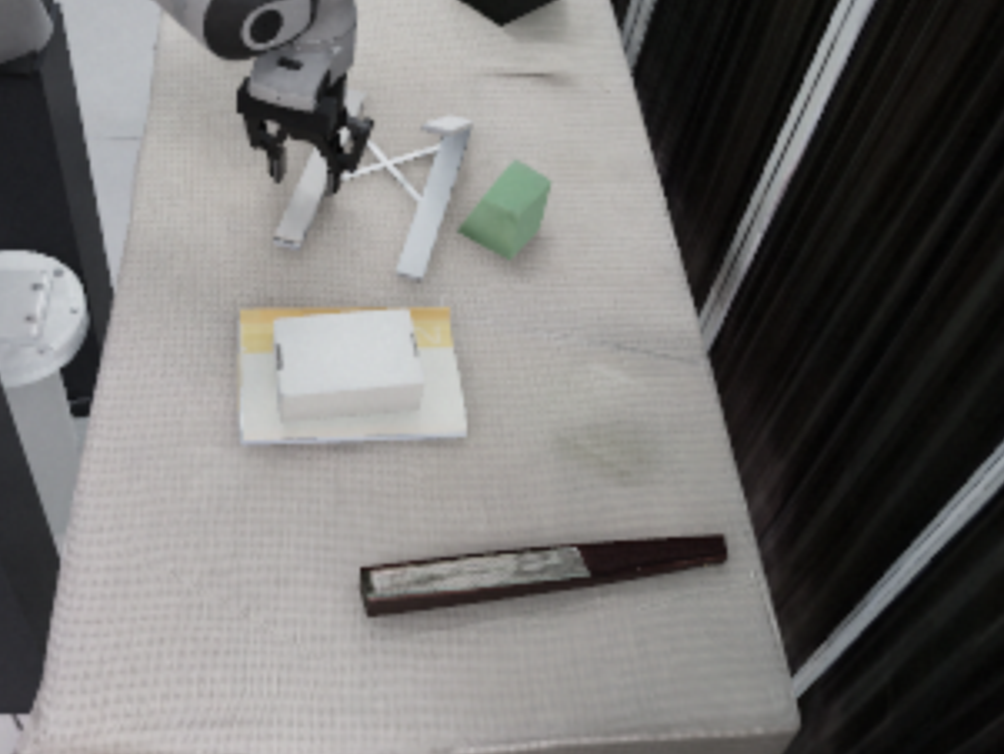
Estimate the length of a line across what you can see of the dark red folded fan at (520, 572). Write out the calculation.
Actual size: about 32.4 cm
Endpoints: (360, 593), (726, 547)
Size in the image = sqrt((726 - 360)^2 + (593 - 547)^2) = 369 px
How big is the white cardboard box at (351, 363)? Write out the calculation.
Actual size: about 13.3 cm
Endpoints: (274, 370), (419, 358)
Size in the image = sqrt((419 - 274)^2 + (370 - 358)^2) = 145 px
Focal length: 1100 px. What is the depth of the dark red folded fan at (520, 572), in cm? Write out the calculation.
Distance = focal length * actual size / size in the image = 1100 * 32.4 / 369 = 96.6 cm
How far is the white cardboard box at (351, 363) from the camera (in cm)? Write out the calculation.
Distance = focal length * actual size / size in the image = 1100 * 13.3 / 145 = 100.9 cm
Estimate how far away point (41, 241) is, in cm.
150.9
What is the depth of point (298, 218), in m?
1.155
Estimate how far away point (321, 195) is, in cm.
118.3
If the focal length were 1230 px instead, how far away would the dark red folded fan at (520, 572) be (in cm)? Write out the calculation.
Distance = focal length * actual size / size in the image = 1230 * 32.4 / 369 = 108.0 cm
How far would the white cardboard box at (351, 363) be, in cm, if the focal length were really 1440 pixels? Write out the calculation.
Distance = focal length * actual size / size in the image = 1440 * 13.3 / 145 = 132.1 cm
